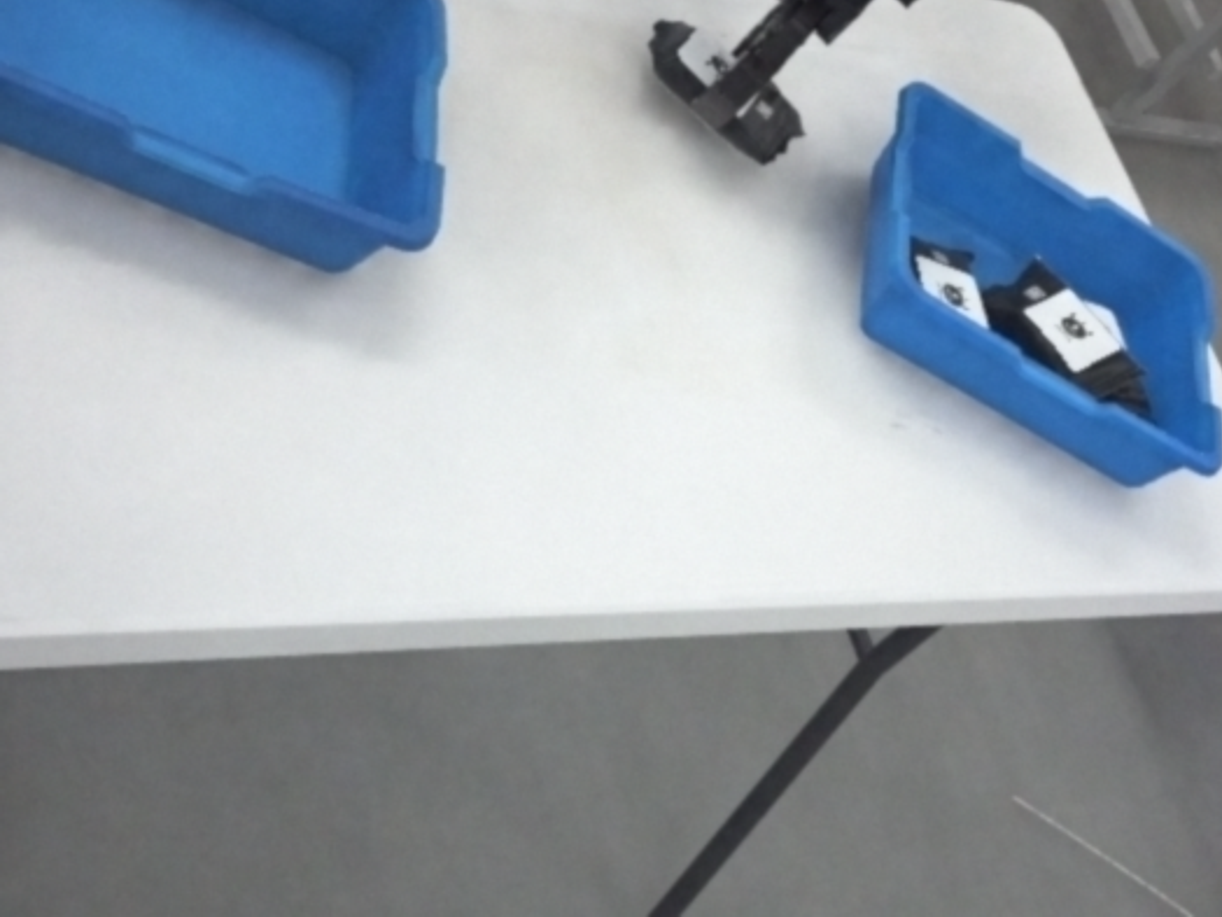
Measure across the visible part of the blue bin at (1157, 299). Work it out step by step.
Actual span ≈ 31.4 cm
Opposite edges: (869, 193), (1212, 399)
Span in pixels = √((1212 - 869)² + (399 - 193)²) = 400 px
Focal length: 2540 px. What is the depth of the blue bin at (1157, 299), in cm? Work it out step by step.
Distance = focal length · actual span / span in pixels = 2540 · 31.4 / 400 = 199.4 cm
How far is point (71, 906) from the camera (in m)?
2.083
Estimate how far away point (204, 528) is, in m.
1.402
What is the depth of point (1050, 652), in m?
3.040
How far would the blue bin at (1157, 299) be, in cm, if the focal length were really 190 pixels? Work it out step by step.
Distance = focal length · actual span / span in pixels = 190 · 31.4 / 400 = 14.9 cm
